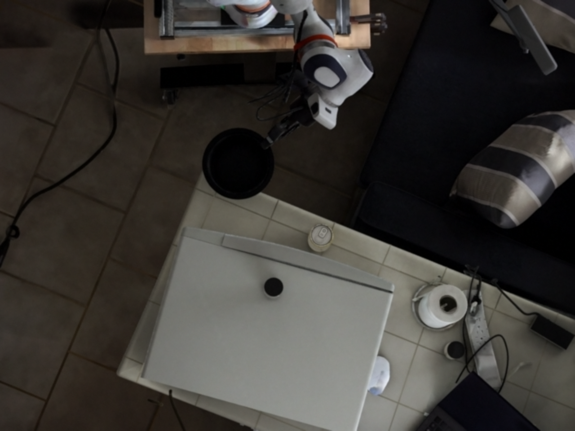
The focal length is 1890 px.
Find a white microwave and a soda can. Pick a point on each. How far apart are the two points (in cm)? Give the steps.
White microwave: at (308, 380), depth ~ 447.3 cm
Soda can: at (324, 233), depth ~ 467.6 cm
Difference in the image plane ~ 34.8 cm
Depth difference = 467.6 - 447.3 = 20.3 cm
Total distance = sqrt(difference in the image plane**2 + depth difference**2) = sqrt(34.8**2 + 20.3**2) = 40.3 cm
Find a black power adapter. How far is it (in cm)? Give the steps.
Position in the image: (546, 328)
Opposite edges: (533, 321), (570, 342)
Size in pixels = sqrt((570 - 533)**2 + (342 - 321)**2) = 43 px
Physical size ~ 10.8 cm
Distance = focal length * physical size / size in pixels = 1890 * 10.8 / 43 = 474.7 cm
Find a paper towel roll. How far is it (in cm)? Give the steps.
Position in the image: (447, 294)
Opposite edges: (422, 286), (454, 323)
Size in pixels = sqrt((454 - 422)**2 + (323 - 286)**2) = 49 px
Physical size ~ 12.5 cm
Distance = focal length * physical size / size in pixels = 1890 * 12.5 / 49 = 482.1 cm
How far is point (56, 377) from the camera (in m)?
5.71
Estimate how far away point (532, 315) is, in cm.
480.7
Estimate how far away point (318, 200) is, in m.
5.77
